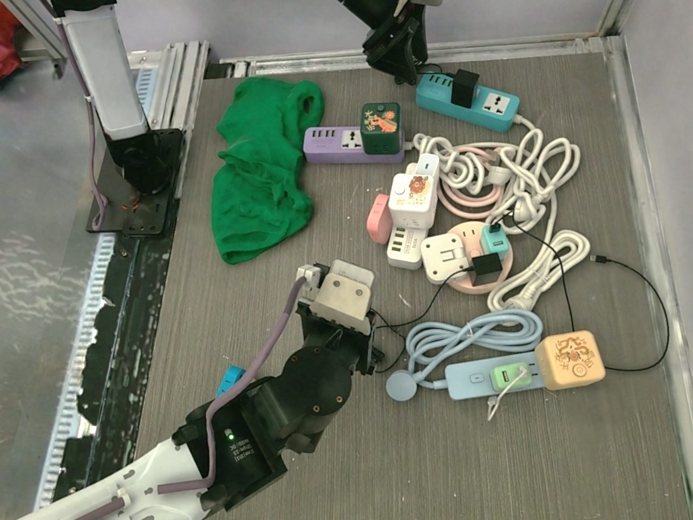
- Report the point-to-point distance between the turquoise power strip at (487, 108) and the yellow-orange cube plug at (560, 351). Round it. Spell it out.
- sixteen inches
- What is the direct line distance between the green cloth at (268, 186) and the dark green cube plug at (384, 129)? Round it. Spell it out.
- eight inches
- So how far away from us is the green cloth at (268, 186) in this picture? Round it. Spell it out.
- thirty inches
